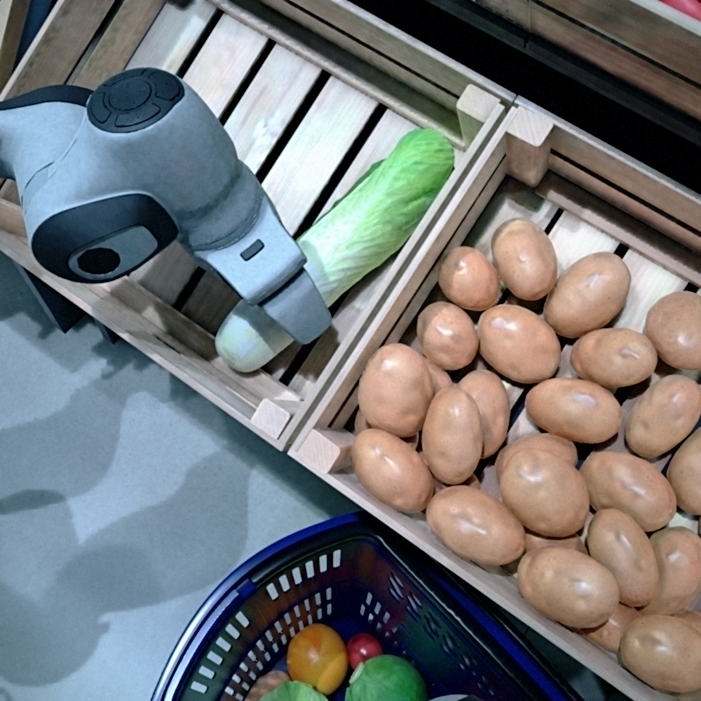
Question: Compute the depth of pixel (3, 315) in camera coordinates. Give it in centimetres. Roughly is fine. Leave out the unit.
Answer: 133

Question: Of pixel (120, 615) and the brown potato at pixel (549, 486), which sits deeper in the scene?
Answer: pixel (120, 615)

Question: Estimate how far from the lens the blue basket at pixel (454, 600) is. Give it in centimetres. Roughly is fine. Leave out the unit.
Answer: 82

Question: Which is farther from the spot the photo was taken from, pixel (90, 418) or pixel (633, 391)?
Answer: pixel (90, 418)

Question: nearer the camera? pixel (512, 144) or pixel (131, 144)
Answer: pixel (131, 144)

